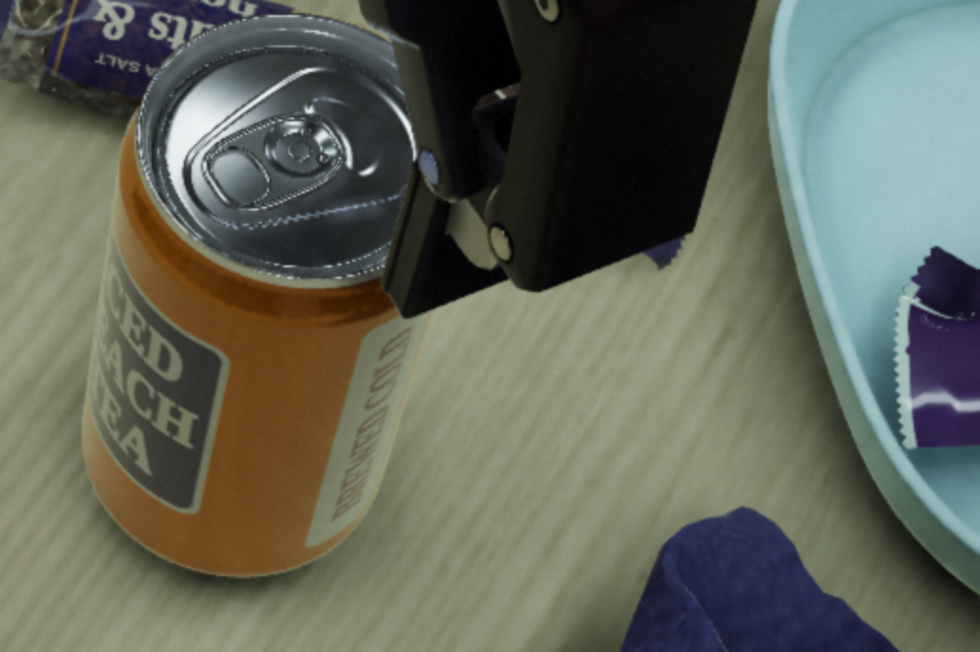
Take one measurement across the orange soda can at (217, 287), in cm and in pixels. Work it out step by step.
Actual size: about 5.6 cm
Endpoints: (102, 271), (431, 318)
Apparent size = sqrt((431 - 102)^2 + (318 - 271)^2) = 332 px
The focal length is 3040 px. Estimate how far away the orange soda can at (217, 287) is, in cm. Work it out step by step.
Depth = focal length * actual size / apparent size = 3040 * 5.6 / 332 = 51.3 cm
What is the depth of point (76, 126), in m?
0.617
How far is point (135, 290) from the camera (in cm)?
50.1
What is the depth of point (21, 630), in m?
0.555
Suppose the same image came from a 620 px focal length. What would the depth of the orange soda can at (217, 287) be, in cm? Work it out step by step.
Depth = focal length * actual size / apparent size = 620 * 5.6 / 332 = 10.5 cm
